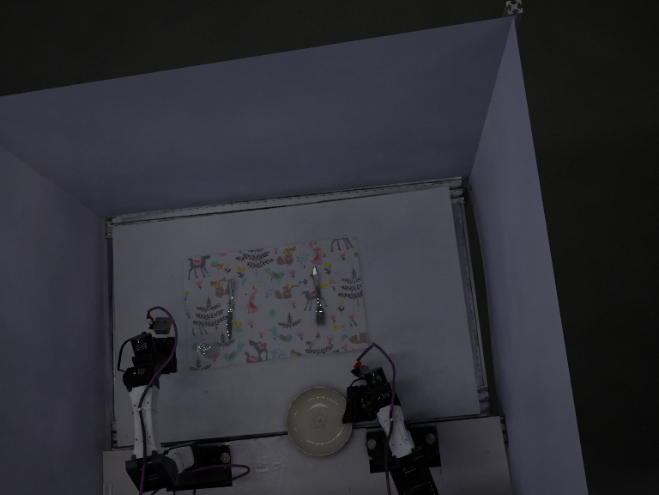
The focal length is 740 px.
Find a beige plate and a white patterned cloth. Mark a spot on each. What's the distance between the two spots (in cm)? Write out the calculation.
Beige plate: pixel (309, 412), depth ≈ 222.4 cm
White patterned cloth: pixel (258, 322), depth ≈ 230.6 cm
Offset across the image ≈ 30.3 cm
Depth offset = 230.6 − 222.4 = 8.2 cm
Distance = √(offset across the image² + depth offset²) = √(30.3² + 8.2²) = 31.4 cm
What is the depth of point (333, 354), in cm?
226.1
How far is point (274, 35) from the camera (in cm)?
338.4
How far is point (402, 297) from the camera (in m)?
2.28
